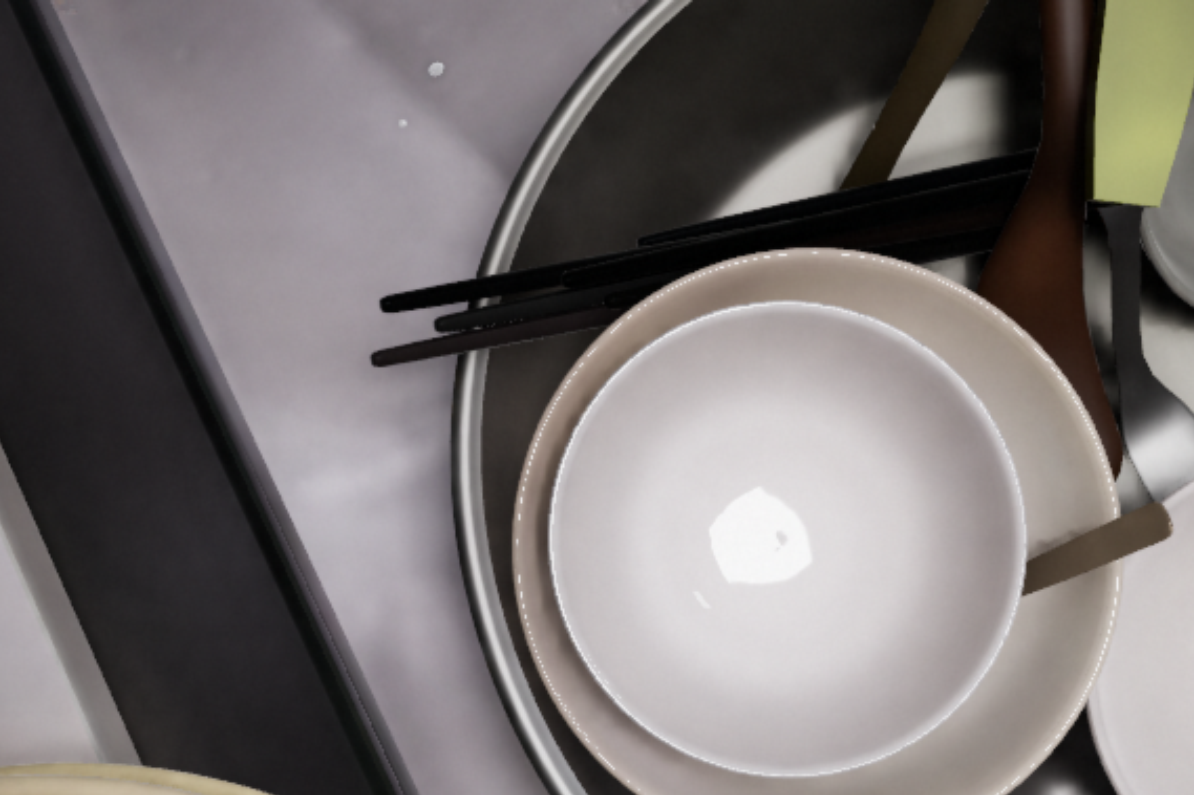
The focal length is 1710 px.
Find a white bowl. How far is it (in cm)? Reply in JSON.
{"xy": [802, 449], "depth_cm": 45.2}
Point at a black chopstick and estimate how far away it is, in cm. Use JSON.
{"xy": [655, 261], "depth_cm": 42.7}
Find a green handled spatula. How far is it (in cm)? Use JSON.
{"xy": [1127, 156], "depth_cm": 42.5}
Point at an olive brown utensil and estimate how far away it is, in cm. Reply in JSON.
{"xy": [939, 34], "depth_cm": 44.1}
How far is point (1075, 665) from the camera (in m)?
0.414
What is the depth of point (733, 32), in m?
0.451
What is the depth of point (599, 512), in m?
0.430
